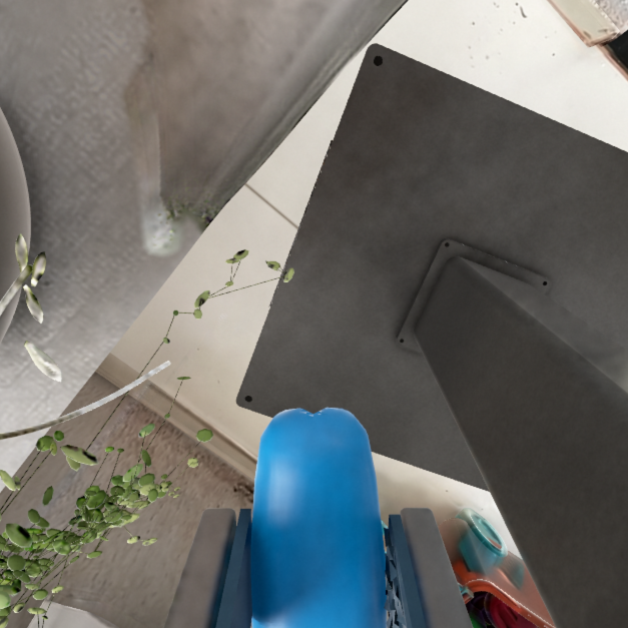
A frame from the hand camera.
Which is more close to camera, the spot at pixel <601, 145> or the spot at pixel <219, 616>? The spot at pixel <219, 616>
Of the spot at pixel <126, 397> and the spot at pixel <424, 435>, which lies nearer to the camera? The spot at pixel <424, 435>
At what distance from the camera does the spot at pixel <133, 441> appear? Roughly is fine. ~38 inches
Give me the range from the camera to the spot at pixel <166, 497>. Roughly is fine. ~36 inches
